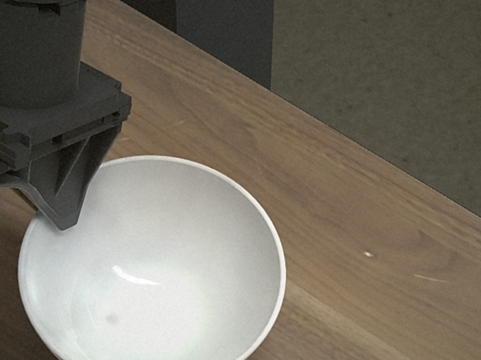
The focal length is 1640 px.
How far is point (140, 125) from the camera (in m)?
1.024
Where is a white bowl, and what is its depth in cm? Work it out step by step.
Location: (148, 313)
Endpoints: (51, 351), (256, 201)
Apparent span = sqrt((256 - 51)^2 + (351 - 201)^2) = 254 px
True span: about 13.7 cm
Distance from the camera = focal length * true span / apparent span = 1640 * 13.7 / 254 = 88.5 cm
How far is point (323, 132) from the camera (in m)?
1.025
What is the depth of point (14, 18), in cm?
76.0
